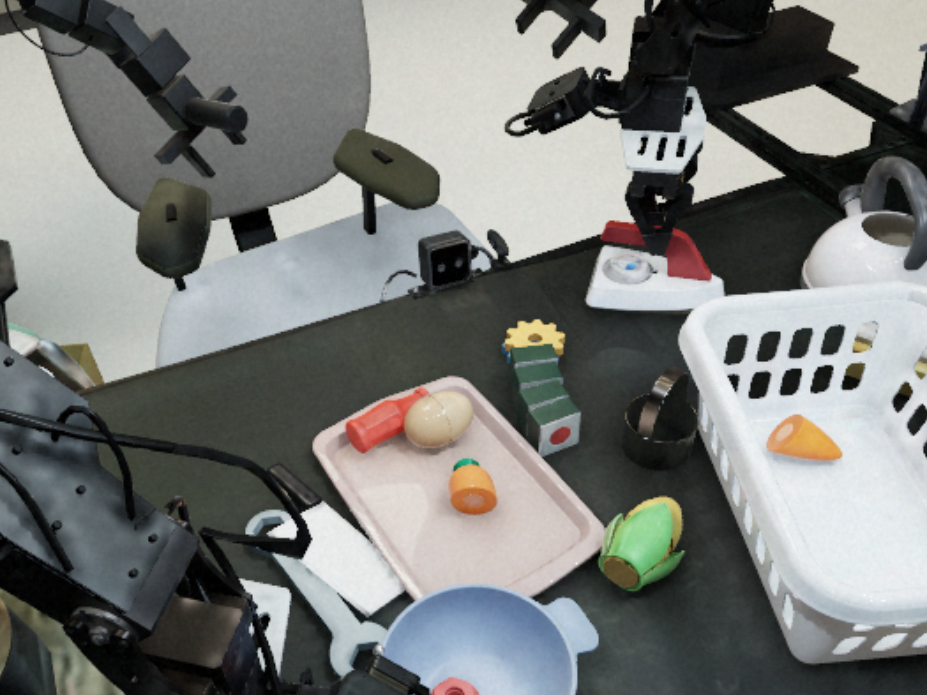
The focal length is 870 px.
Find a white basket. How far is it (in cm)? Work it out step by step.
Location: (830, 547)
Edge pixels: (820, 287), (854, 659)
Apparent size = √((854 - 820)² + (659 - 287)²) = 374 px
True size ≈ 26.7 cm
Depth = focal length · true size / apparent size = 870 · 26.7 / 374 = 62.1 cm
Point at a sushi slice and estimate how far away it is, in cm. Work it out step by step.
Location: (548, 431)
Edge pixels: (528, 436), (580, 417)
Apparent size = √((580 - 528)² + (436 - 417)²) = 55 px
True size ≈ 4.5 cm
Depth = focal length · true size / apparent size = 870 · 4.5 / 55 = 71.2 cm
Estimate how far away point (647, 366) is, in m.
0.768
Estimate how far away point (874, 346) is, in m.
0.673
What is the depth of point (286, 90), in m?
1.305
